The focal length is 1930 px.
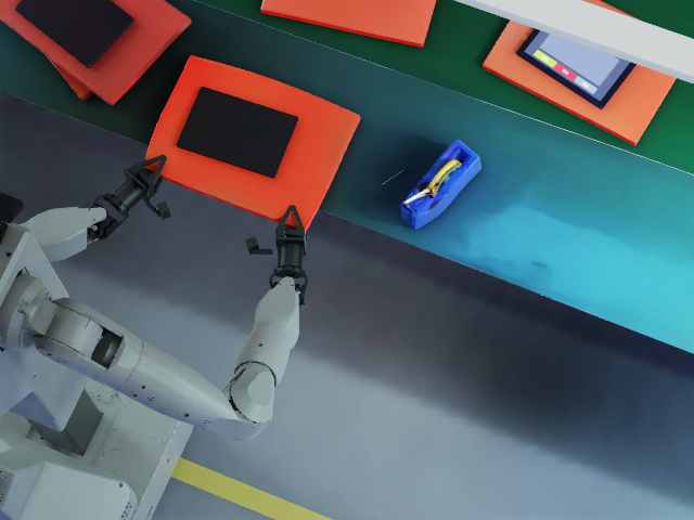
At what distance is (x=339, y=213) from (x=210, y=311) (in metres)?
0.89

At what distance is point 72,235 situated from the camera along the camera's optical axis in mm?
4389

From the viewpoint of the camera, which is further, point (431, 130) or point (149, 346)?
point (431, 130)

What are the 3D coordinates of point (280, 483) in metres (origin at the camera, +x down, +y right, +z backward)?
(0.592, -0.176, -5.100)

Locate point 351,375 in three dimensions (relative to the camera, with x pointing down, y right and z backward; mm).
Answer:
(310, 13, -5186)

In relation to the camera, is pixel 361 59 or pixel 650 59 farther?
pixel 361 59

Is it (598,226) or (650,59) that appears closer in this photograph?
(650,59)

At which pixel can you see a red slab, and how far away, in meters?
[332, 131], 4.522 meters

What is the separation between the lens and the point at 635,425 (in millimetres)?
5107

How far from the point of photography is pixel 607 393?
16.856 ft

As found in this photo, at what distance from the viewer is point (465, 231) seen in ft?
14.62

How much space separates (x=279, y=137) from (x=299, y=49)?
25.0 cm

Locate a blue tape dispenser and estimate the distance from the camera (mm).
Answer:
(420, 196), 4392 mm

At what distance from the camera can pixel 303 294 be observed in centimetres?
437.8

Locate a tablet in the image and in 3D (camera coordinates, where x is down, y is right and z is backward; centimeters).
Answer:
(220, 140), at (-28.0, -29.5, -451.2)

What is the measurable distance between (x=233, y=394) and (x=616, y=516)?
57.21 inches

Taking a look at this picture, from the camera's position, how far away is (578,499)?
5049 millimetres

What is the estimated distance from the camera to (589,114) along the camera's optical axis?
177.70 inches

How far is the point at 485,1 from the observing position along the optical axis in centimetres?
345.8

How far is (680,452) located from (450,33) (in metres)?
1.31
